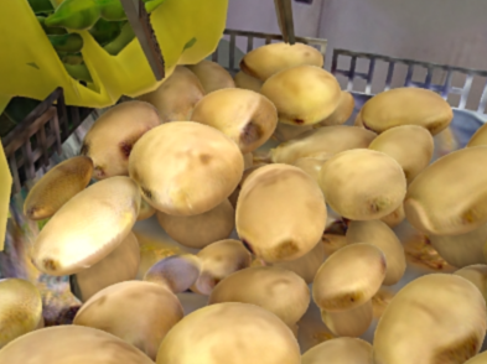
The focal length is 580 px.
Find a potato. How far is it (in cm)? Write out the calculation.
Location: (272, 234)
Endpoints: (235, 213), (327, 213)
Span in the image = 327 - 235 = 92 px
Physical span: about 6.8 cm
Depth = focal length * physical span / span in the image = 580 * 6.8 / 92 = 42.9 cm
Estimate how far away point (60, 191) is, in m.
0.444
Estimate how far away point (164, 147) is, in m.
0.458
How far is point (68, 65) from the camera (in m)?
0.513
